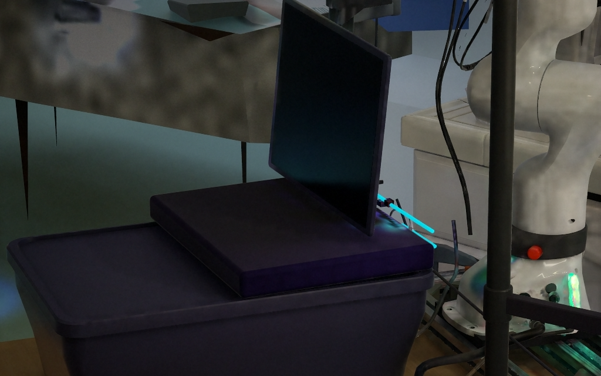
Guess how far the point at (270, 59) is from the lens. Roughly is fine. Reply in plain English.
Depth: 5.1m.
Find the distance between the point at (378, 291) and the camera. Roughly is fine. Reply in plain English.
The depth is 2.8m.
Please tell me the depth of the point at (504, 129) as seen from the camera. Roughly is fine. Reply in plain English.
2.6m, roughly.
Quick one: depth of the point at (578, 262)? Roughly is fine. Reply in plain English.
Depth: 3.0m.
